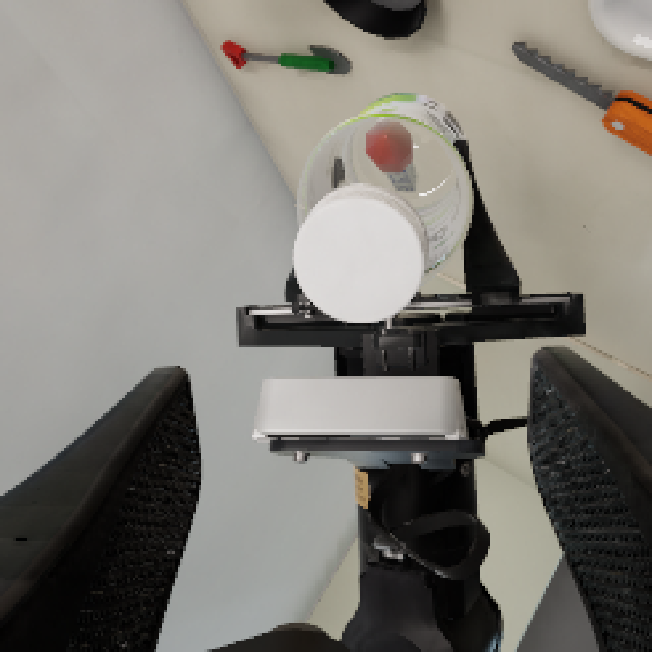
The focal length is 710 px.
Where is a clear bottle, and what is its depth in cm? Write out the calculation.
Location: (425, 176)
Edge pixels: (321, 140), (471, 213)
Apparent span = √((471 - 321)² + (213 - 140)²) = 167 px
Physical span ≈ 6.2 cm
Distance = focal length · physical span / apparent span = 710 · 6.2 / 167 = 26.4 cm
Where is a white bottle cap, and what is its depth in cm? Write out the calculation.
Location: (372, 271)
Edge pixels: (361, 188), (361, 323)
Apparent span = 323 - 188 = 135 px
Physical span ≈ 4.1 cm
Distance = focal length · physical span / apparent span = 710 · 4.1 / 135 = 21.6 cm
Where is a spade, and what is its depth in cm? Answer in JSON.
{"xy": [237, 56], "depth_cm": 71.2}
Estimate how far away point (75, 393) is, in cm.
81.4
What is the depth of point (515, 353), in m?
1.036
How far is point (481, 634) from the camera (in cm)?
32.2
